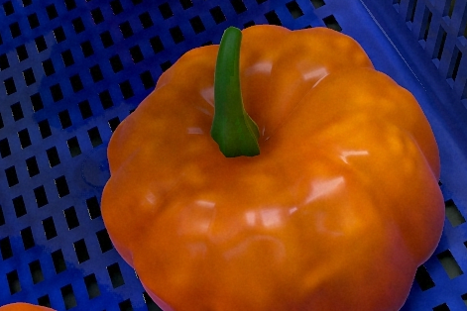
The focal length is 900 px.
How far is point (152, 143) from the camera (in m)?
0.22
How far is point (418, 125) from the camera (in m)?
0.21
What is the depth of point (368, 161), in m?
0.19
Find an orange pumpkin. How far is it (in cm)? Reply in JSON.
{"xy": [288, 156], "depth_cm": 20.1}
